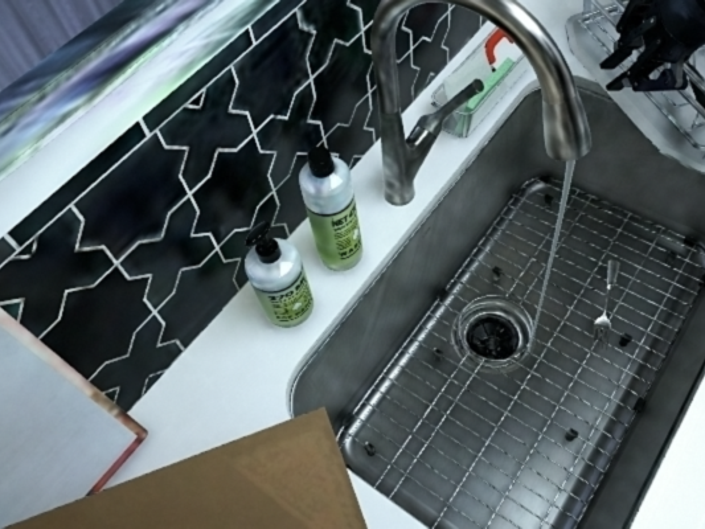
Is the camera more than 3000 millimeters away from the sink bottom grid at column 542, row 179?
No.

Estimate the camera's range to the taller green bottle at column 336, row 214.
769 millimeters.

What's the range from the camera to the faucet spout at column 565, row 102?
599 millimeters.

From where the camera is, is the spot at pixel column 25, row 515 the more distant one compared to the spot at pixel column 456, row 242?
No.

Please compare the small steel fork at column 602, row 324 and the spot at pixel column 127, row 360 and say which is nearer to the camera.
The spot at pixel column 127, row 360.

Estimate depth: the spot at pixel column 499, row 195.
1157 millimeters.

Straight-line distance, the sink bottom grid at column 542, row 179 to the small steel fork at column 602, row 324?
317 millimeters.

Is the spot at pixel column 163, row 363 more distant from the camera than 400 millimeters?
Yes.

